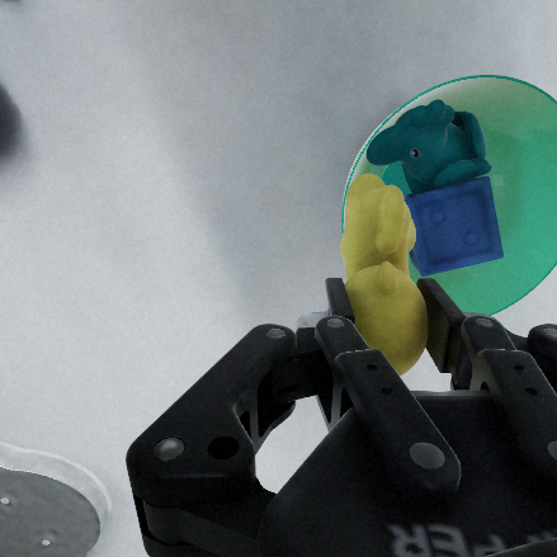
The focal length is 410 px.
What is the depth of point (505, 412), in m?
0.087
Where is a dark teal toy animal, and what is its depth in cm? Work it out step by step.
Location: (433, 138)
Endpoints: (378, 165), (481, 129)
Size in pixels = sqrt((481 - 378)^2 + (165 - 129)^2) = 109 px
Real size: about 6.5 cm
Depth = focal length * real size / size in pixels = 410 * 6.5 / 109 = 24.4 cm
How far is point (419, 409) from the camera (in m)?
0.083
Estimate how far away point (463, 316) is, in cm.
13.4
